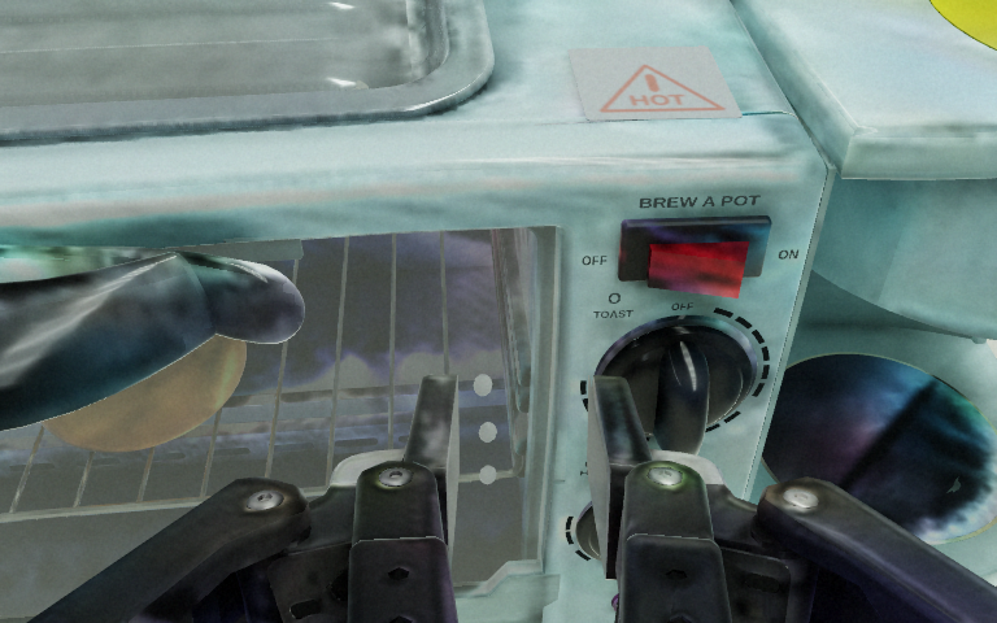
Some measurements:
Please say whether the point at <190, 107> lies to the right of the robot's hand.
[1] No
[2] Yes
1
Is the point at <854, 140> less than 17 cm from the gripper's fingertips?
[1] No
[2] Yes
2
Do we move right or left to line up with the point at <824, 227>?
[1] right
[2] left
1
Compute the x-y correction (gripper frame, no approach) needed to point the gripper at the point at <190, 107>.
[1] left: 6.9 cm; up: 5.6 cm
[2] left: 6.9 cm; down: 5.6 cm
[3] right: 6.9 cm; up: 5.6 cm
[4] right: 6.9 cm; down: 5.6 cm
1
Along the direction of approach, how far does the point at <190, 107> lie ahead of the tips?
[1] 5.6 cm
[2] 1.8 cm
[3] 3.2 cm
3
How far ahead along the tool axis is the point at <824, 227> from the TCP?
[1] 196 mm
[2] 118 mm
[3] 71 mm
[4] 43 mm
3
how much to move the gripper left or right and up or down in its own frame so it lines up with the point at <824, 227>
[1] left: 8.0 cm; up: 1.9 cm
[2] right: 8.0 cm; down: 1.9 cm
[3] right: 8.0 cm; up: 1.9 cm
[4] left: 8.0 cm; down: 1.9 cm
3
